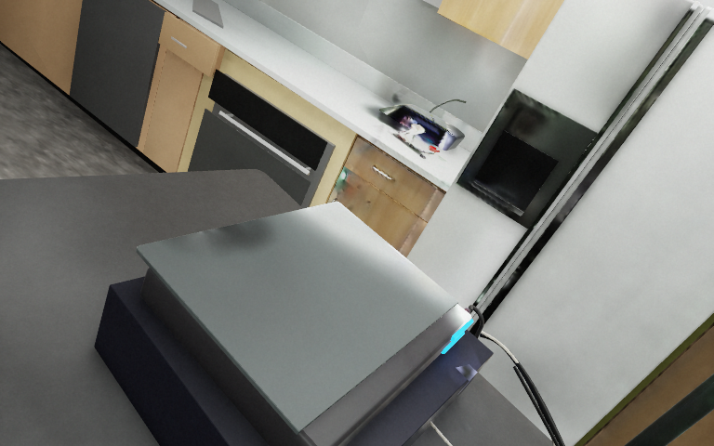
farther one between the kitchen drawer near column 398, row 183 and point column 665, row 216: kitchen drawer near column 398, row 183
point column 507, row 308 depth estimate (cm): 166
point column 40, row 374 camera range (cm): 47
depth at point column 583, row 33 (cm): 136
